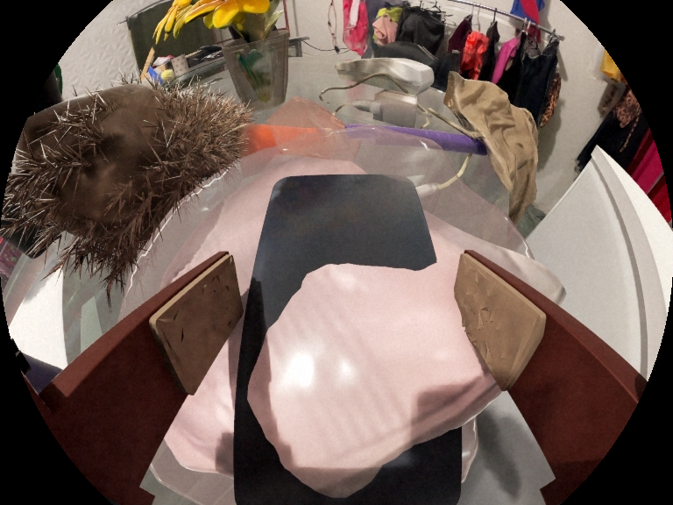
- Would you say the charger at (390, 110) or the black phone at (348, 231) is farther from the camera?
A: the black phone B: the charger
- B
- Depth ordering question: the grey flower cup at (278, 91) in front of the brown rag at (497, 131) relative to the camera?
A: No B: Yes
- A
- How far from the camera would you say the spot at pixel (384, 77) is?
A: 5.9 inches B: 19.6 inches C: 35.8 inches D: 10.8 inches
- D
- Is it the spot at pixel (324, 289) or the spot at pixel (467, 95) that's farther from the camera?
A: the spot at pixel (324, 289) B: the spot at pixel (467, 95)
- B
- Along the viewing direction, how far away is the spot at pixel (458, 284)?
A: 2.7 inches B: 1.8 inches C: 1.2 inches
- A
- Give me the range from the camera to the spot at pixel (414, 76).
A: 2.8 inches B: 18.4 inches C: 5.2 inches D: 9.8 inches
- D
